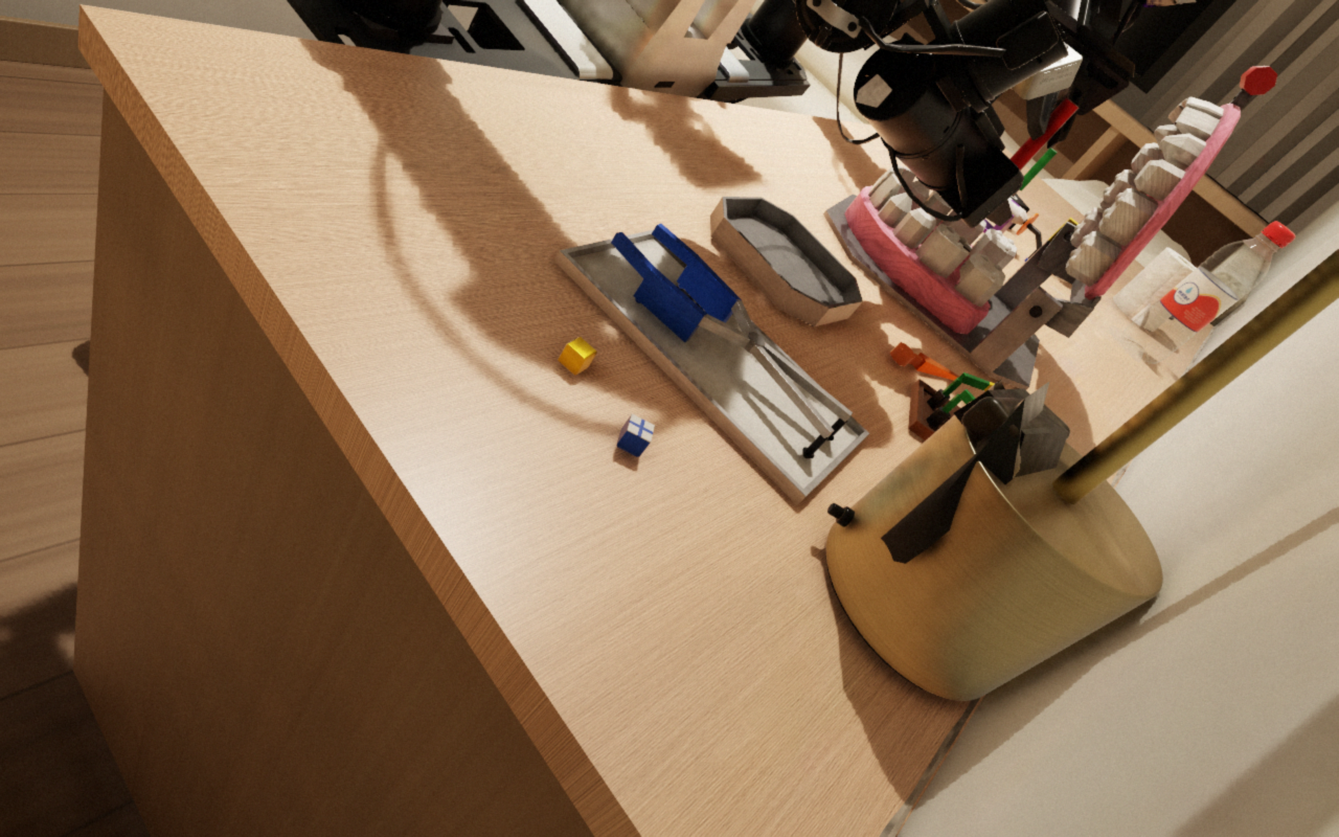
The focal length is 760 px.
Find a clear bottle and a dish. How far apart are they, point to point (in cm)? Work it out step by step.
Clear bottle: pixel (1205, 303), depth: about 95.0 cm
Dish: pixel (767, 252), depth: about 62.0 cm
Difference in the image plane: about 58.8 cm
Depth difference = 95.0 - 62.0 = 33.0 cm
Distance = sqrt(difference in the image plane^2 + depth difference^2) = sqrt(58.8^2 + 33.0^2) = 67.4 cm
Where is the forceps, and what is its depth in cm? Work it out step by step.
Pixel: (683, 308)
Edge pixels: (617, 232), (835, 434)
Size in the image = sqrt((835 - 617)^2 + (434 - 232)^2) = 297 px
True size: about 17.7 cm
Distance from the camera = focal length * true size / size in the image = 760 * 17.7 / 297 = 45.3 cm
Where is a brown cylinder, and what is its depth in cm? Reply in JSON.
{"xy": [961, 611], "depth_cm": 33.9}
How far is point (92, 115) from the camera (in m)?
1.407
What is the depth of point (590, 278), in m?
0.452
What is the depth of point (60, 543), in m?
0.917
